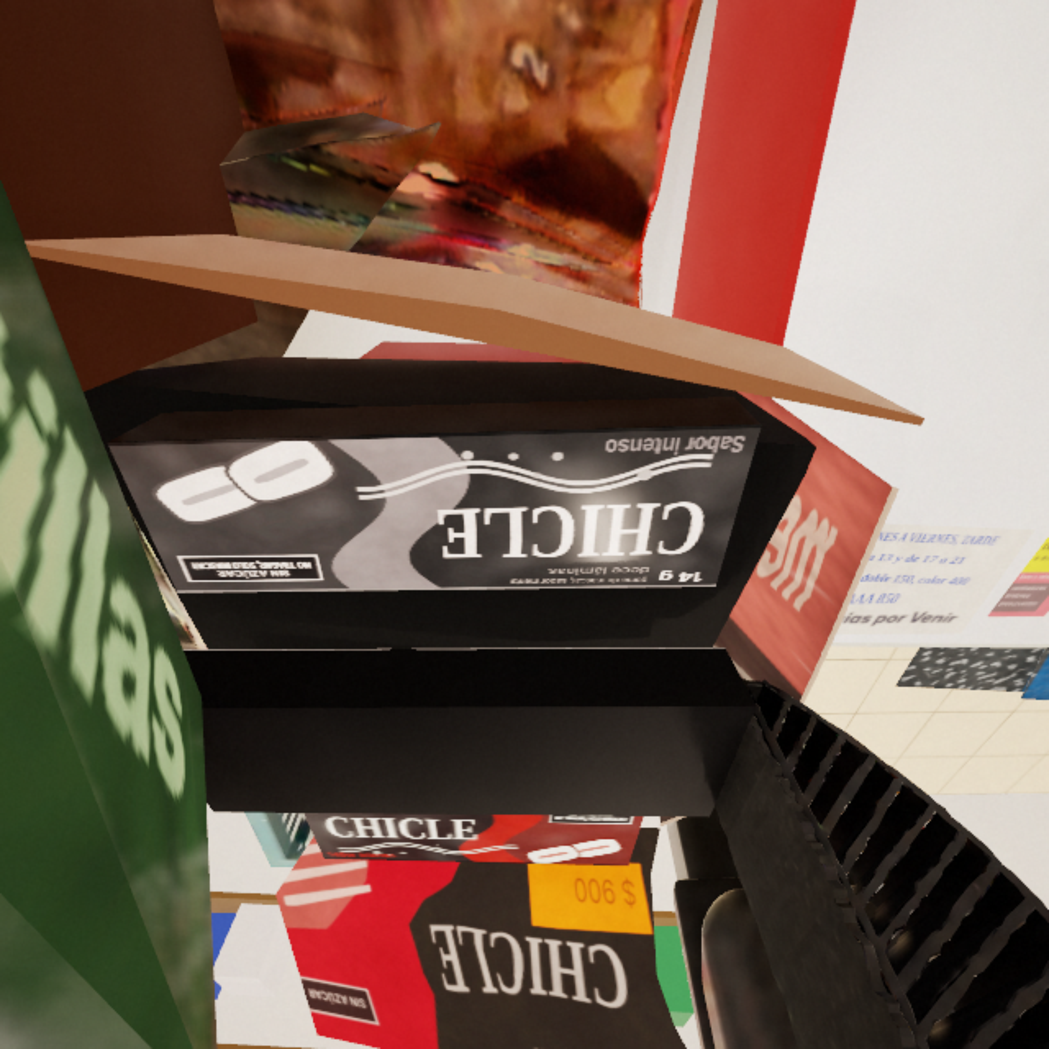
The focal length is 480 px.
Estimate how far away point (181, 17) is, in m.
0.08
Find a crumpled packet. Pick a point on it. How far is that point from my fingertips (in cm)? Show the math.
Where the fingertips would meet: pixel (464, 653), depth ≈ 10.4 cm
Crumpled packet: pixel (322, 169), depth ≈ 9.3 cm
Ahead = object depth − fingertip depth = 9.3 − 10.4 = -1.1 cm
Right of the fingertips ≈ -2.6 cm
Down from the fingertips ≈ -9.7 cm
Straight-line distance = √(ahead² + right² + down²) = √((-1.1)² + (-2.6)² + (-9.7)²) = 10.1 cm
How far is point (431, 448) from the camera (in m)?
0.07
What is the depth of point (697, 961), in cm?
40.8
